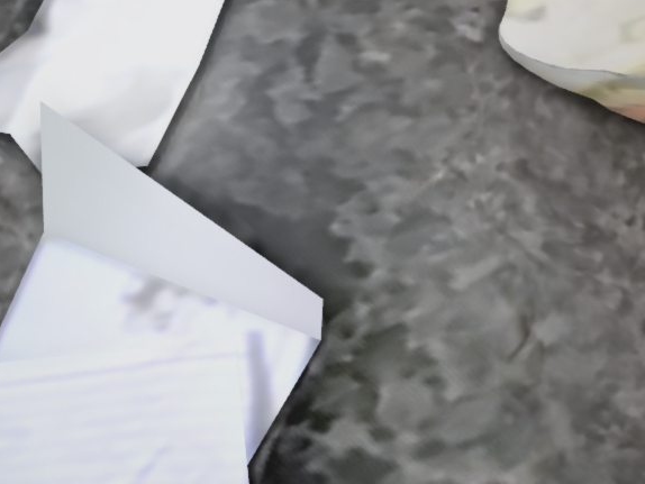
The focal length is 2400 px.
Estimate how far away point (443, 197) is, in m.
0.931
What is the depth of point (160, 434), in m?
0.877
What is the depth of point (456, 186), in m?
0.934
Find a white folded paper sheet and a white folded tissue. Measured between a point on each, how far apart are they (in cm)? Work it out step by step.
White folded paper sheet: pixel (167, 277), depth ~ 90.5 cm
White folded tissue: pixel (124, 34), depth ~ 94.5 cm
Difference across the image ~ 9.6 cm
Depth difference = 94.5 - 90.5 = 4.0 cm
Straight-line distance = sqrt(difference across the image**2 + depth difference**2) = sqrt(9.6**2 + 4.0**2) = 10.4 cm
